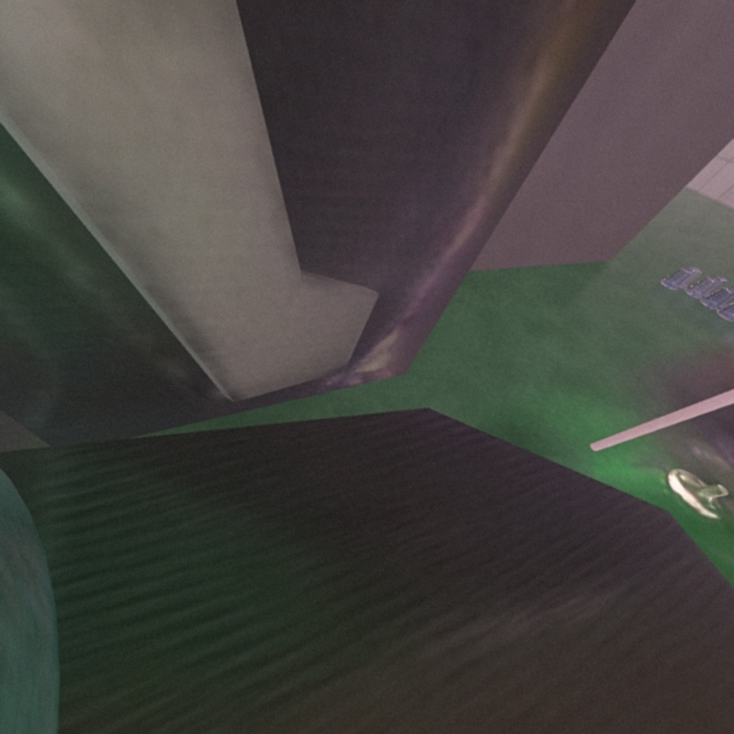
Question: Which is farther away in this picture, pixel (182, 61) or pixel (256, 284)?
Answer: pixel (256, 284)

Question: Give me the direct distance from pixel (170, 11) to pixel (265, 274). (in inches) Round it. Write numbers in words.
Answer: two inches

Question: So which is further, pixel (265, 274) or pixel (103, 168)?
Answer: pixel (265, 274)

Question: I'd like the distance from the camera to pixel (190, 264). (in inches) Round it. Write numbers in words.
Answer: three inches

